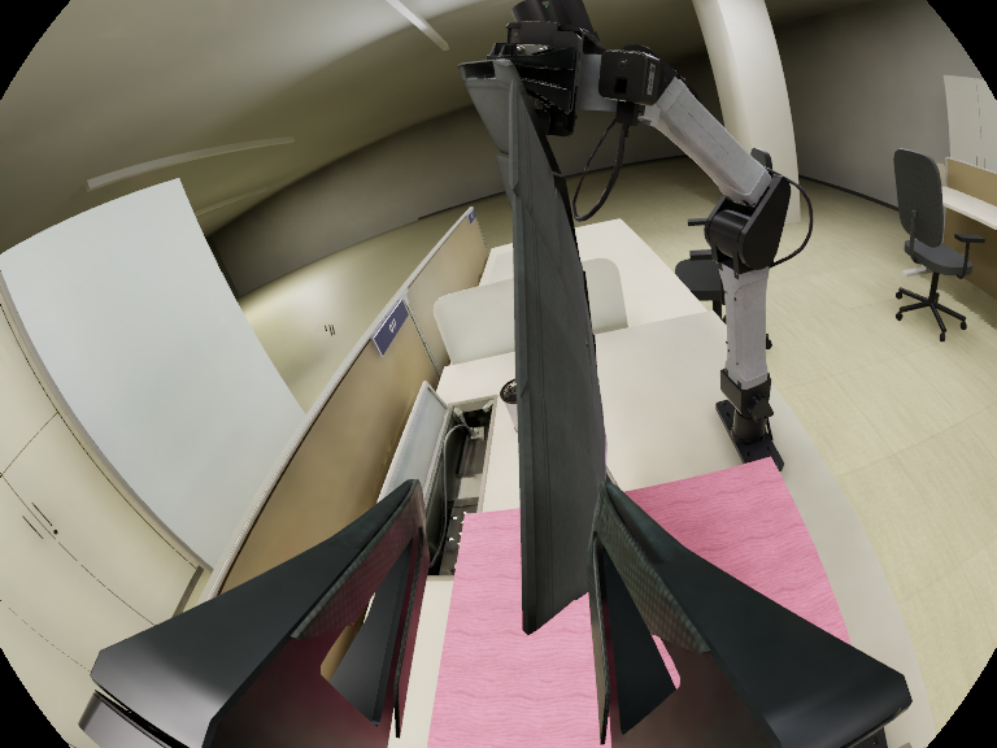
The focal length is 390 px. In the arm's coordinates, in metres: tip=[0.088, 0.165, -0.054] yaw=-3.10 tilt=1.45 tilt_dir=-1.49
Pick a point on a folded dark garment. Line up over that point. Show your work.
Folded dark garment: pixel (556, 482)
Spot straight below the gripper: (521, 536)
Offset right in the image: about 0.008 m
Offset up in the image: about 0.030 m
Image right, in the arm's axes = (cos(yaw), sin(yaw)) = (cos(-3.10), sin(-3.10)) = (-0.999, -0.042)
Image up, in the arm's axes = (-sin(yaw), cos(yaw)) = (0.042, -0.999)
Move = offset right * image right + offset up * image up = 0.008 * (-0.999, -0.042) + 0.030 * (0.042, -0.999) = (-0.007, -0.030) m
Goal = tip + move = (0.088, 0.165) + (-0.007, -0.030) = (0.081, 0.135) m
Distance to move = sqrt((-0.007)^2 + (-0.030)^2) = 0.031 m
Lined up before the move (within 0.02 m)? 0.031 >= 0.02, so no
